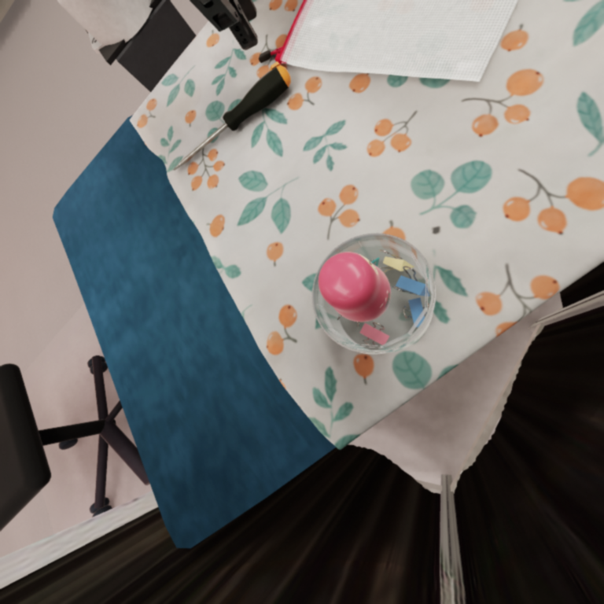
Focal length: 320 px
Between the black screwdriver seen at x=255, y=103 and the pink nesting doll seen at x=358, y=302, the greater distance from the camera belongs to the black screwdriver.
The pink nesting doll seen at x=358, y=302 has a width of 0.035 m.
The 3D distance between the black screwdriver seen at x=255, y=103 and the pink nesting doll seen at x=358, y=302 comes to 0.341 m.
